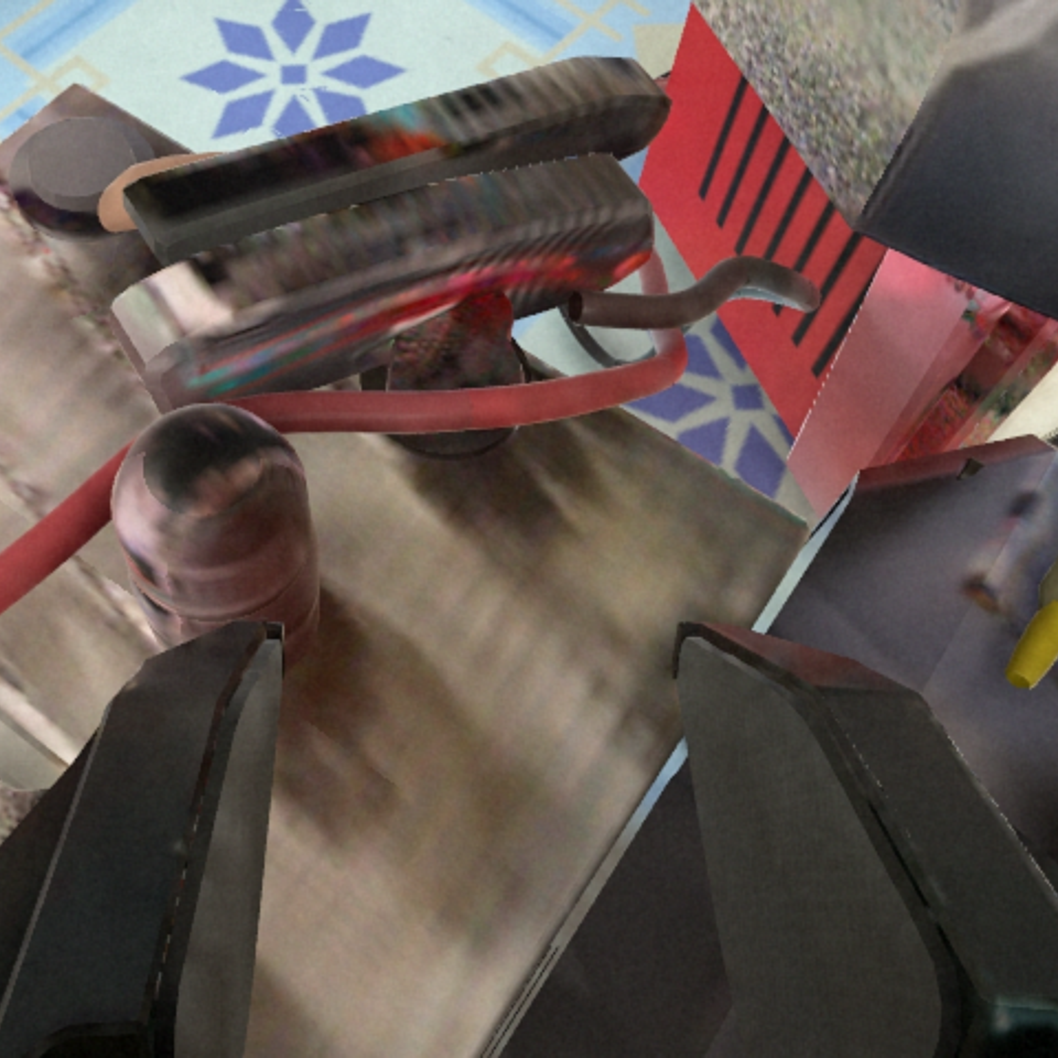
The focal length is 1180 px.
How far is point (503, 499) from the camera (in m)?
0.159
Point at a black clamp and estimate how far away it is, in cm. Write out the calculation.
Location: (239, 234)
Endpoints: (367, 114), (418, 325)
Size in the image = √((418 − 367)² + (325 − 114)²) = 217 px
Actual size ≈ 2.9 cm
Depth = focal length × actual size ÷ size in the image = 1180 × 2.9 ÷ 217 = 15.8 cm
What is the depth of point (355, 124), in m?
0.155
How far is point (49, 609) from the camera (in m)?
0.149
